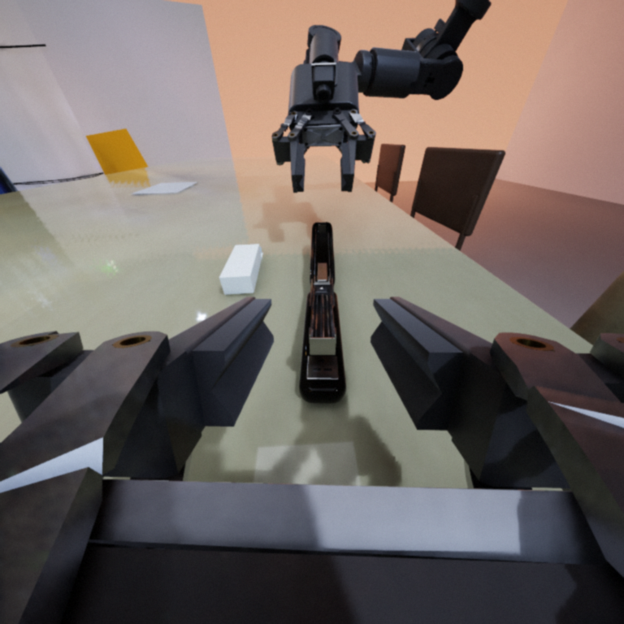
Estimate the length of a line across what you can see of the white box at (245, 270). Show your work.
Actual size: about 3.6 cm
Opposite edges: (225, 265), (258, 273)
Size in the image = sqrt((258 - 225)^2 + (273 - 265)^2) = 34 px
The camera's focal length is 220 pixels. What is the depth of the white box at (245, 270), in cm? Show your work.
Depth = focal length * actual size / size in the image = 220 * 3.6 / 34 = 23.3 cm
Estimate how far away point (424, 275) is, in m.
0.250
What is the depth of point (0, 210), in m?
0.550
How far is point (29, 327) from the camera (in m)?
0.192
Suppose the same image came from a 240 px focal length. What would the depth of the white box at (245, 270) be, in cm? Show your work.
Depth = focal length * actual size / size in the image = 240 * 3.6 / 34 = 25.4 cm
